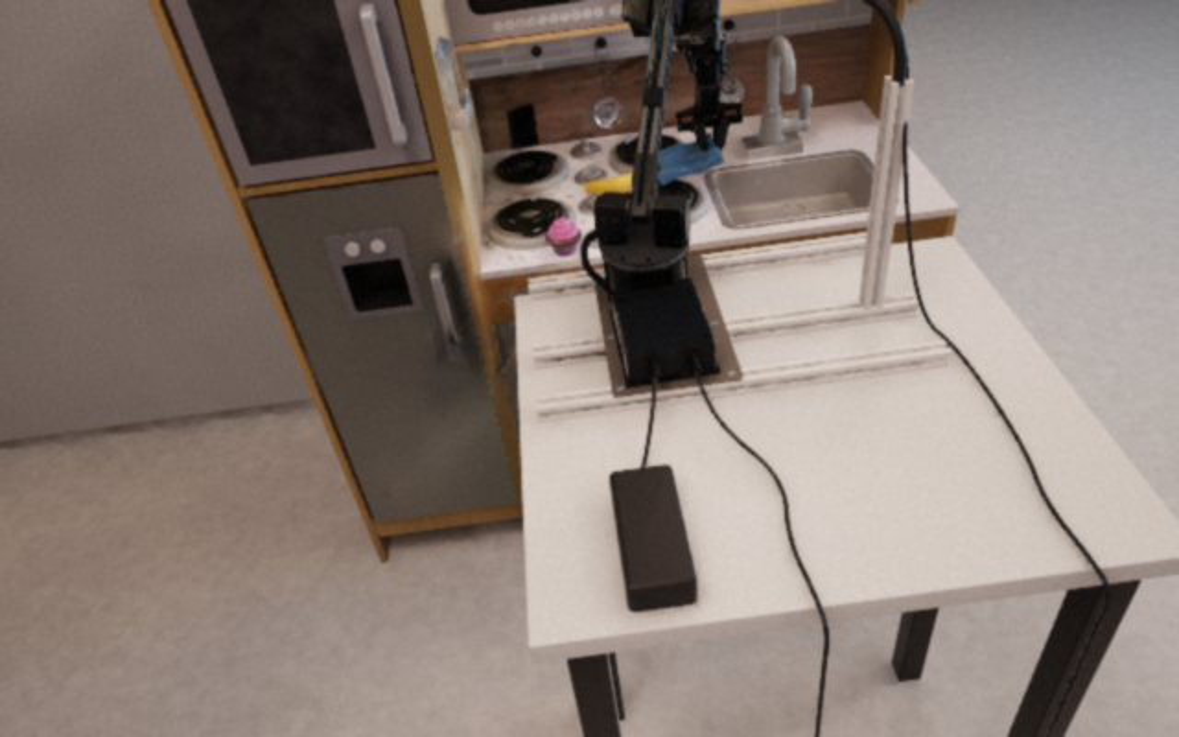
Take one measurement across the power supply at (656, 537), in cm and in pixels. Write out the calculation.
True span ≈ 5.7 cm
Endpoints: (617, 543), (686, 533)
Span in pixels = √((686 − 617)² + (543 − 533)²) = 70 px
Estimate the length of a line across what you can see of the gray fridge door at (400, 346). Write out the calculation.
True span ≈ 25.4 cm
Endpoints: (313, 367), (475, 329)
Span in pixels = √((475 − 313)² + (367 − 329)²) = 166 px
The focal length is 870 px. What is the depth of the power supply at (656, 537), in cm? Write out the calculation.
Distance from the camera = focal length × true span / span in pixels = 870 × 5.7 / 70 = 70.8 cm
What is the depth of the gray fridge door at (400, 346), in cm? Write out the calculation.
Distance from the camera = focal length × true span / span in pixels = 870 × 25.4 / 166 = 133.1 cm
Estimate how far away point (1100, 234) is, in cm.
218.6
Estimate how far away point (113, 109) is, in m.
1.512
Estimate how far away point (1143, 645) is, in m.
1.349
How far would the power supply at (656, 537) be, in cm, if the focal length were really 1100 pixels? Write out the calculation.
Distance from the camera = focal length × true span / span in pixels = 1100 × 5.7 / 70 = 89.6 cm
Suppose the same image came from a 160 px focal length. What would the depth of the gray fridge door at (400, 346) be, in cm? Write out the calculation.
Distance from the camera = focal length × true span / span in pixels = 160 × 25.4 / 166 = 24.5 cm
